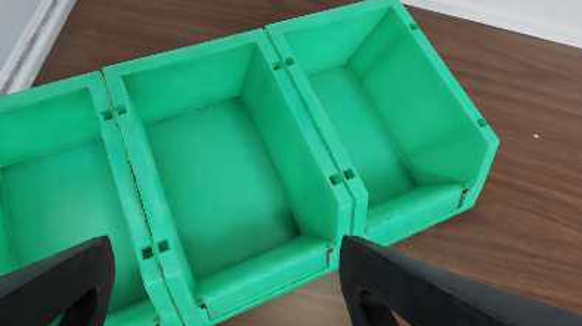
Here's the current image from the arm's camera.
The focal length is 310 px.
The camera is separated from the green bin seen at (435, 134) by 28.3 centimetres.
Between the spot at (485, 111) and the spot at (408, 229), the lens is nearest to the spot at (408, 229).
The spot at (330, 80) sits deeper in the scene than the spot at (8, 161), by 11.8 centimetres.
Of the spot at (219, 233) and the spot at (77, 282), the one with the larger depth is the spot at (219, 233).
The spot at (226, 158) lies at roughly 26.7 centimetres from the camera.
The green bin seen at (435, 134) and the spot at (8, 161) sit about 34.9 centimetres from each other.
